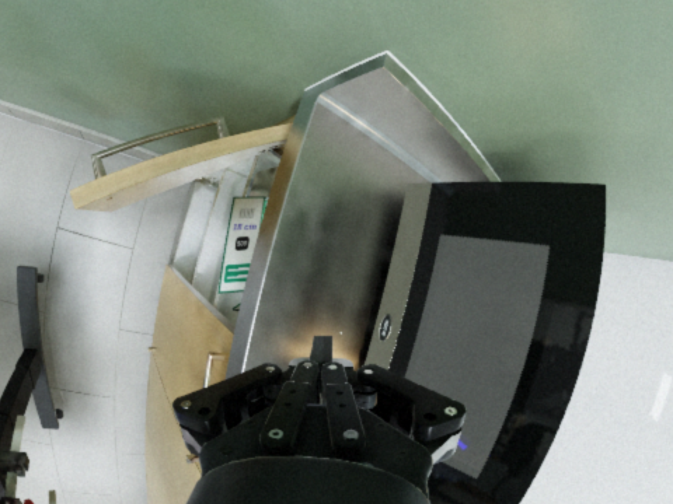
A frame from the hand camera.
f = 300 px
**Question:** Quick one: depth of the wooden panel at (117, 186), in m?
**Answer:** Roughly 0.225 meters

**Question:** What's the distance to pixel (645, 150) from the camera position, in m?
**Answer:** Roughly 0.195 meters

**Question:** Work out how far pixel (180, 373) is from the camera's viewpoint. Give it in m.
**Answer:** Roughly 0.547 meters

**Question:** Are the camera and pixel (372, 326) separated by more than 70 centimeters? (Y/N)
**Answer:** N

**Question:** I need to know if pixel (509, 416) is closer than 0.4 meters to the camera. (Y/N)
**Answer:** Y

